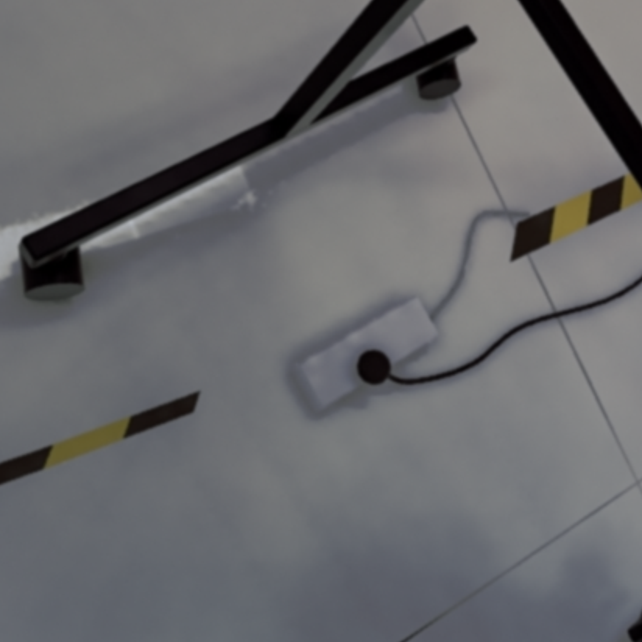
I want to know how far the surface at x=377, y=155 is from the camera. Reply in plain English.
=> I'd estimate 1.075 m.
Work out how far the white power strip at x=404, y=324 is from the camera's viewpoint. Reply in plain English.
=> I'd say 0.996 m.
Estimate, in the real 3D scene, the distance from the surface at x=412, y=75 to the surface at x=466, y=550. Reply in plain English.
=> Somewhere around 0.540 m.
